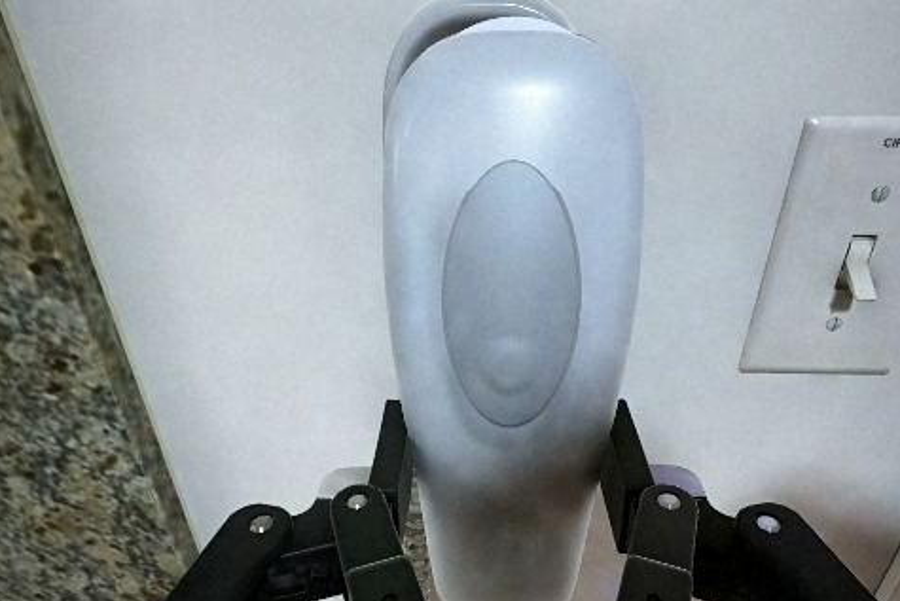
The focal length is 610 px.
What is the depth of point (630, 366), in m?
0.29
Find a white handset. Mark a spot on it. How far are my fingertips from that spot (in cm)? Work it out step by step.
Where the fingertips would meet: pixel (505, 420), depth ≈ 17.9 cm
White handset: pixel (520, 156), depth ≈ 11.6 cm
Ahead = object depth − fingertip depth = 11.6 − 17.9 = -6.3 cm
Right of the fingertips ≈ 0.0 cm
Down from the fingertips ≈ -5.8 cm
Total distance = √(ahead² + right² + down²) = √((-6.3)² + 0.0² + (-5.8)²) = 8.6 cm
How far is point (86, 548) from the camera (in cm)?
34.5
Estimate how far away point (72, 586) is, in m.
0.36
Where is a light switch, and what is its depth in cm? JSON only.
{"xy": [889, 196], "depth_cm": 24.1}
